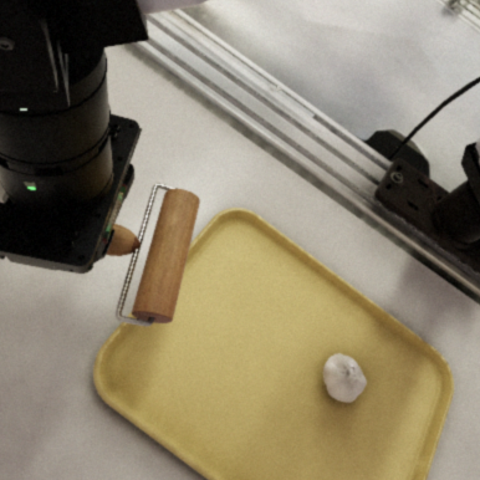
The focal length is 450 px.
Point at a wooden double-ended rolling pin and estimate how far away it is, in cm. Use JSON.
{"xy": [161, 271], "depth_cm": 32.9}
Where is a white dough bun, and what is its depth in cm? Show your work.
Location: (343, 369)
Edges: (327, 386), (360, 368)
Apparent size = √((360 - 327)² + (386 - 368)²) = 38 px
Real size ≈ 3.7 cm
Depth = focal length × real size / apparent size = 450 × 3.7 / 38 = 43.8 cm
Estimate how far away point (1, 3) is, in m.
0.104
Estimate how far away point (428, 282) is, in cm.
52.9
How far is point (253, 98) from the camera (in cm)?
54.7
